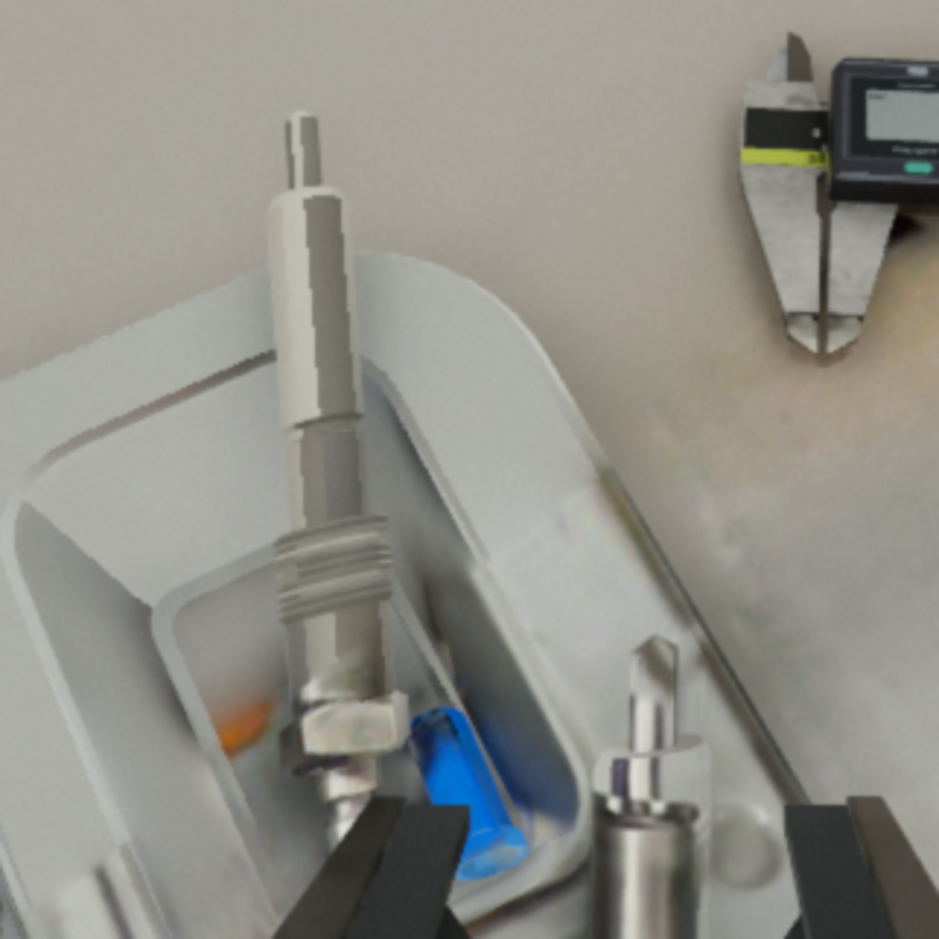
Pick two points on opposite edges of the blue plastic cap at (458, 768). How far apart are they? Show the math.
True size ≈ 2.8 cm
Opposite edges: (437, 708), (496, 874)
Apparent size = √((496 - 437)² + (874 - 708)²) = 176 px
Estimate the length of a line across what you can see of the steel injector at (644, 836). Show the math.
True size ≈ 1.6 cm
Opposite edges: (592, 836), (711, 838)
Apparent size = √((711 - 592)² + (838 - 836)²) = 119 px
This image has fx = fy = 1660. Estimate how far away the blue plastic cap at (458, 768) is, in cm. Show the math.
Distance from the camera = focal length × true size / apparent size = 1660 × 2.8 / 176 = 26.4 cm
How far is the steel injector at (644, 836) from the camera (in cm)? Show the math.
Distance from the camera = focal length × true size / apparent size = 1660 × 1.6 / 119 = 22.3 cm
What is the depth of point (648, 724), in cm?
22.2
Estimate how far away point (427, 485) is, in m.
0.261
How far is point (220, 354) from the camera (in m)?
0.268
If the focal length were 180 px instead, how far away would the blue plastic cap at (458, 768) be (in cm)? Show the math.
Distance from the camera = focal length × true size / apparent size = 180 × 2.8 / 176 = 2.9 cm
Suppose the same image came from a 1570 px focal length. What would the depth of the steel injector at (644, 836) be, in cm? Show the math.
Distance from the camera = focal length × true size / apparent size = 1570 × 1.6 / 119 = 21.1 cm
